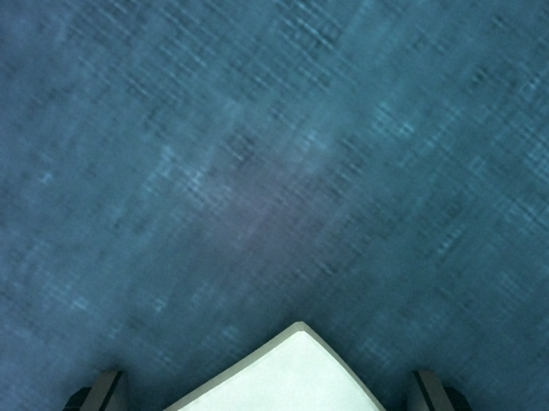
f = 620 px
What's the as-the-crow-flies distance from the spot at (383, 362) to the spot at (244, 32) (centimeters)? About 10.5 cm.
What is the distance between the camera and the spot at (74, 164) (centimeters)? About 17.2 cm.
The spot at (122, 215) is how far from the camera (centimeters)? About 17.6 cm.
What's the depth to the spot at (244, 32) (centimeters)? About 16.3 cm.
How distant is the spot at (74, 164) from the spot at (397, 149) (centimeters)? About 8.9 cm.
